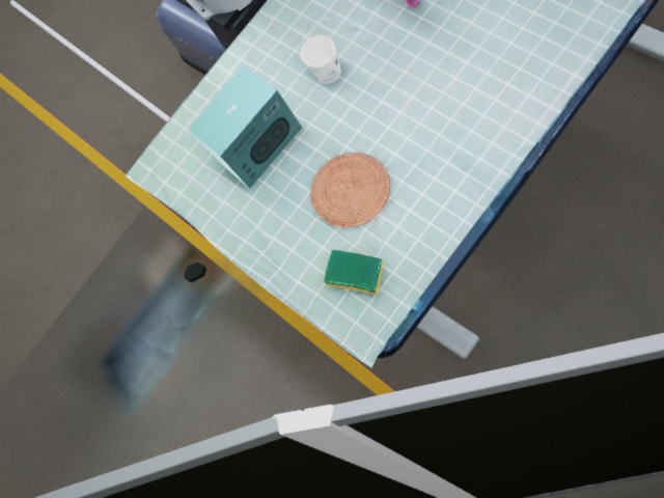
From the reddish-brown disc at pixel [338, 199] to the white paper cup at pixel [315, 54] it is 0.32 m.
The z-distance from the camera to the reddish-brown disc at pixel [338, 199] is 1.59 m.
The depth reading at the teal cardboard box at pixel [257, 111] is 1.53 m.
